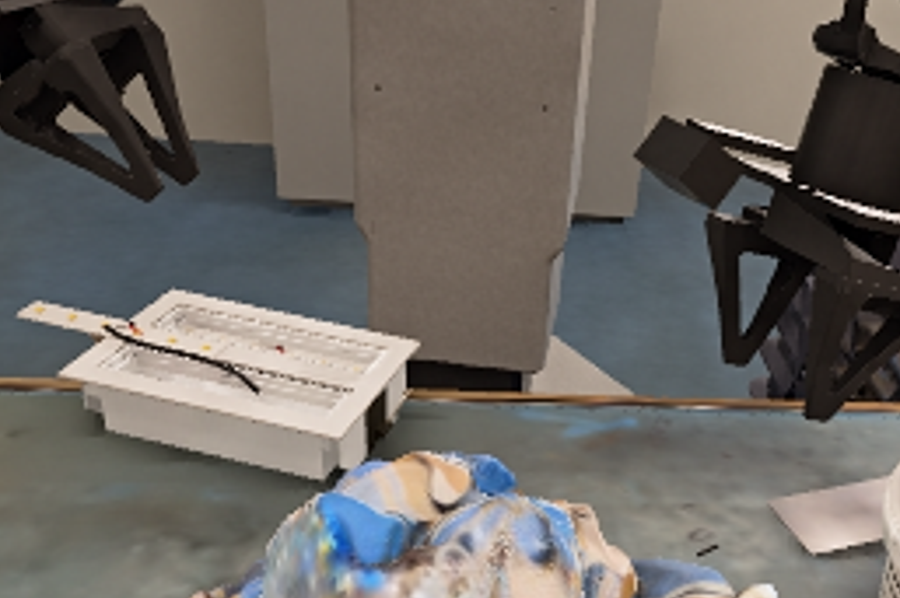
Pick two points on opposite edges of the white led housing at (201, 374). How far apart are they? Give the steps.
Real span ~ 16.1 cm
Opposite edges: (88, 350), (395, 416)
Apparent span = sqrt((395 - 88)**2 + (416 - 350)**2) = 314 px
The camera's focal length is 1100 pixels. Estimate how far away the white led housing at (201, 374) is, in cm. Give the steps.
Depth = focal length * real span / apparent span = 1100 * 16.1 / 314 = 56.4 cm
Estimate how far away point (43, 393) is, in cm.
60.5
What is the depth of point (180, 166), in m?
0.601
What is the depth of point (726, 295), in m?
0.560
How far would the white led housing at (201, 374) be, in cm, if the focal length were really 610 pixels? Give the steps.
Depth = focal length * real span / apparent span = 610 * 16.1 / 314 = 31.3 cm
